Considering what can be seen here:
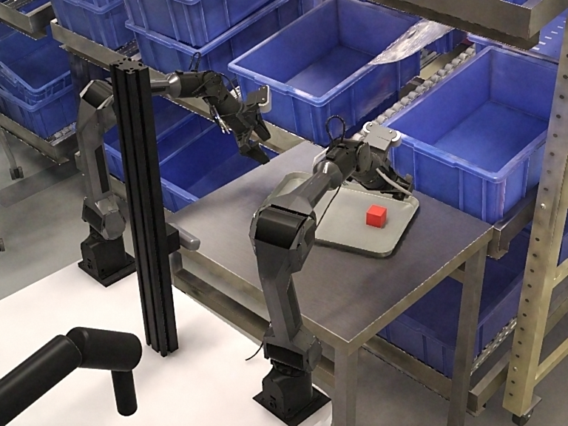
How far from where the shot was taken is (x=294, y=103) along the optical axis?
248.7cm

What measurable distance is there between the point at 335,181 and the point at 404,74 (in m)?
1.161

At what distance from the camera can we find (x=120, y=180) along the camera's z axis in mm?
3410

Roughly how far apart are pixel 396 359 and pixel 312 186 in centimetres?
123.3

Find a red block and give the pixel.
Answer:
(376, 213)

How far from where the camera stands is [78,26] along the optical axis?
10.384 feet

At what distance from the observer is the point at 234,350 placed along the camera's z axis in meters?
1.871

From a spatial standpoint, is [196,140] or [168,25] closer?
[168,25]

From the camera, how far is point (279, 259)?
4.857 feet

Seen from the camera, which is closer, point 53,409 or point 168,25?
point 53,409

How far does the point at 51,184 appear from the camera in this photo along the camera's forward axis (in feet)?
12.526

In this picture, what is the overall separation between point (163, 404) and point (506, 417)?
4.354 ft

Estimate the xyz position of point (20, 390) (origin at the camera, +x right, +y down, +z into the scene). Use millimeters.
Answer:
(-351, 237, 1211)

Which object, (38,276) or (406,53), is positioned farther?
(38,276)

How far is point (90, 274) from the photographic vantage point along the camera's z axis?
6.818 ft

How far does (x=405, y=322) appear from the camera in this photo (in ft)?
8.212

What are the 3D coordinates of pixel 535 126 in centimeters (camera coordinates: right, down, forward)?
(68.5, -23.6, 247.1)

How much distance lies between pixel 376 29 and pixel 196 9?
556mm
